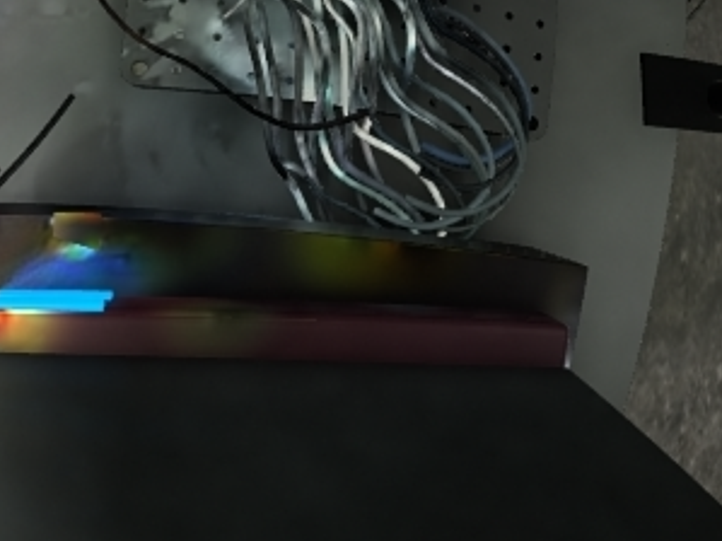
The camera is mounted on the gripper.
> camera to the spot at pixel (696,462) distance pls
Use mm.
1609 mm
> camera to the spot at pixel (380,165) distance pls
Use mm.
479 mm
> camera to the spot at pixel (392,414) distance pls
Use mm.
294 mm
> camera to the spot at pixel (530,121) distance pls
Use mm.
488 mm
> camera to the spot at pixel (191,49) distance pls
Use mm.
425 mm
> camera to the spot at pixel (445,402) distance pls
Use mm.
314 mm
